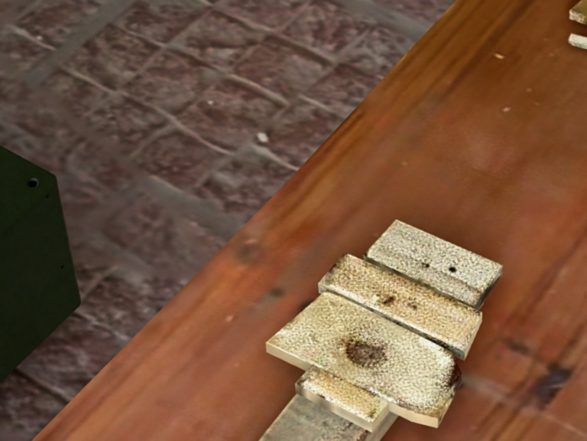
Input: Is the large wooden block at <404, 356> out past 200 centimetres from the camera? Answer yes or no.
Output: no
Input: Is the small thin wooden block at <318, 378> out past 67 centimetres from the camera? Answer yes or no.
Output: yes
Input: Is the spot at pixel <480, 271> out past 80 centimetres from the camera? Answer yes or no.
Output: yes
